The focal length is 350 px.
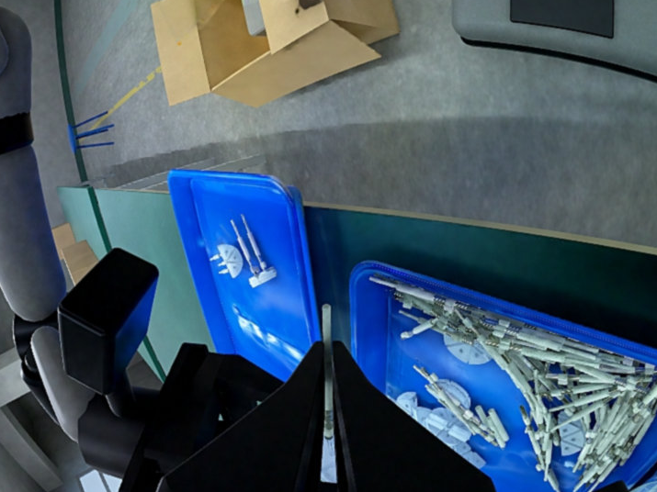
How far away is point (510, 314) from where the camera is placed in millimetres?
168

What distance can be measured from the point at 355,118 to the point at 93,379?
1069 millimetres

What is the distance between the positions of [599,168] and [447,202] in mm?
441

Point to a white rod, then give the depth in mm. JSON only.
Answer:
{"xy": [541, 436], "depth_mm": 186}

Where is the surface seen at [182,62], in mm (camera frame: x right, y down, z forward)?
(-479, -605, 970)

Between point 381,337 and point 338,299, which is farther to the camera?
point 338,299

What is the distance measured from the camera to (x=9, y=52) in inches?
4.87

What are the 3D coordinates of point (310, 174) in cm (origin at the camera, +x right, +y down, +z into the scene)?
(-6.8, -26.7, 128.6)

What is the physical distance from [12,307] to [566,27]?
0.816 meters

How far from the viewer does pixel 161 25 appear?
92.2 cm

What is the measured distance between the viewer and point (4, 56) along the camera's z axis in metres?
0.116

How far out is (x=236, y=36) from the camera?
3.434 feet

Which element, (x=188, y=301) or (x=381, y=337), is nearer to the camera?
(x=381, y=337)

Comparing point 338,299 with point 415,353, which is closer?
point 415,353

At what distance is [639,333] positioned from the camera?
13.9 cm

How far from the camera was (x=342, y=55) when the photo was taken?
77.7 cm

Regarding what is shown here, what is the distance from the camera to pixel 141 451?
0.117 m

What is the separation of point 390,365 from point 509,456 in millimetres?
137
